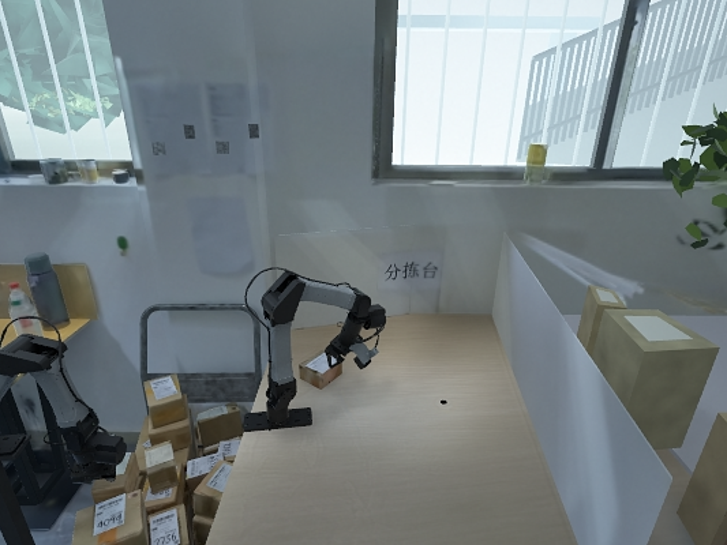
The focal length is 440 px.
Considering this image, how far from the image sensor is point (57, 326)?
1810 mm

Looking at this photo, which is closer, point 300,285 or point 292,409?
point 300,285

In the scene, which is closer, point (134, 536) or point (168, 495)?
point (134, 536)

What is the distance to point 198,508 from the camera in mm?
1378

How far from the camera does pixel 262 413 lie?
132.1 centimetres

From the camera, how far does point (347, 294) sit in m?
1.248

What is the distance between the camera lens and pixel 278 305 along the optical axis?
1.122m

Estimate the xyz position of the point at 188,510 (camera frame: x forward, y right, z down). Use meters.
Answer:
(1.493, -0.604, 0.815)

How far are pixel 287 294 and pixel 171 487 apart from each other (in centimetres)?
84.2

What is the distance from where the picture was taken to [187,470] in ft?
4.983

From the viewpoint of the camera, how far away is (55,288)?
5.806 feet

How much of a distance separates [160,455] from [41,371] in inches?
22.12

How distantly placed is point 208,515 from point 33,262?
3.864ft

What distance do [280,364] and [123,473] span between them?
66.6cm

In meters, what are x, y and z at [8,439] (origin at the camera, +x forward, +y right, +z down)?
(1.206, -0.990, 0.465)

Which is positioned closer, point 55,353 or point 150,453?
point 55,353

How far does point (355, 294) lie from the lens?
1.261 m

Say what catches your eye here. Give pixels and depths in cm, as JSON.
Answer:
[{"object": "parcel", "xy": [169, 397], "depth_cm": 157.9}]
